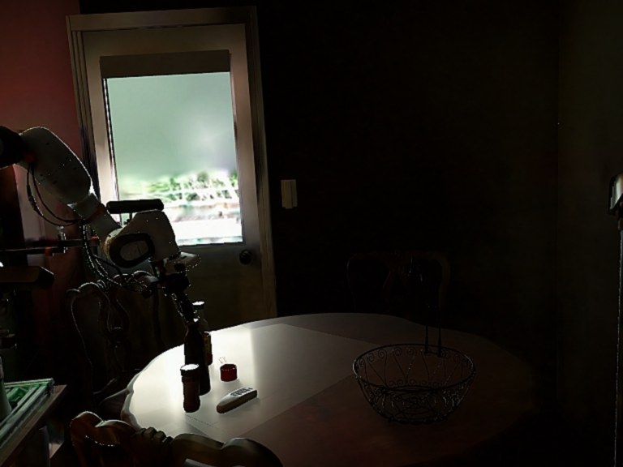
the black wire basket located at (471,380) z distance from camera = 4.3 feet.
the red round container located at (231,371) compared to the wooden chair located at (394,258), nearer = The red round container.
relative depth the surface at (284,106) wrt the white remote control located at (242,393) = 3.8 feet.
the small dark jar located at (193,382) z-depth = 4.8 feet.
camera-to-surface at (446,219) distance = 9.1 feet.
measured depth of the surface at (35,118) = 8.7 feet.
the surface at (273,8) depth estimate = 8.6 feet.
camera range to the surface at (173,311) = 9.2 feet.
